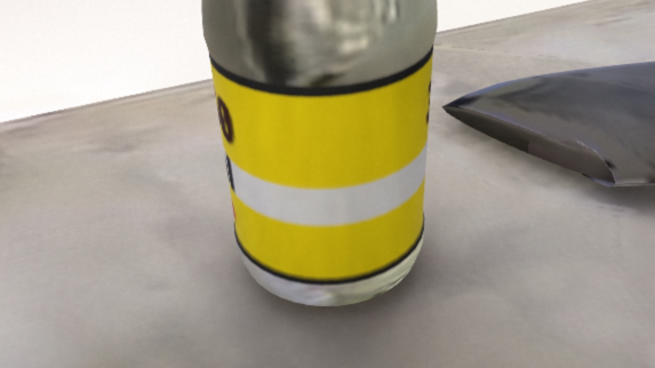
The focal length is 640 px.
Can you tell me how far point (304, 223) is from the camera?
20.1 centimetres

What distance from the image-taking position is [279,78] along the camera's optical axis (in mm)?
172

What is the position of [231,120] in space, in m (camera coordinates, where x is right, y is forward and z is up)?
(-0.029, 0.194, 0.019)

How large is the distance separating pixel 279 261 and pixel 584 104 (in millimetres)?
166

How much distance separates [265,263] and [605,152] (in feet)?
0.49

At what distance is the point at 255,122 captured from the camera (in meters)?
0.18

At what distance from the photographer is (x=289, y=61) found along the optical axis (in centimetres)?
16.8

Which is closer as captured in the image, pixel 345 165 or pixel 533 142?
pixel 345 165

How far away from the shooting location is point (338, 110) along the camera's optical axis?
177 millimetres

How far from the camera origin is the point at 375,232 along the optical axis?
0.21 m

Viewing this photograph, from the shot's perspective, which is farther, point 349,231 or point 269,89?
point 349,231

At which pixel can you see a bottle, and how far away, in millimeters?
(304, 221), 200 millimeters

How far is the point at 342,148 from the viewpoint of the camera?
0.18 meters

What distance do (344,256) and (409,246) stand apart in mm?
28

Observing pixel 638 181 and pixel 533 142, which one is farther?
pixel 533 142

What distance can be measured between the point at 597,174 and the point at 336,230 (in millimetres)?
136

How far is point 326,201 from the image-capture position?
19.5 centimetres

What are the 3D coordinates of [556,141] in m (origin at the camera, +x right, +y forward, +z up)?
(0.100, 0.280, 0.019)
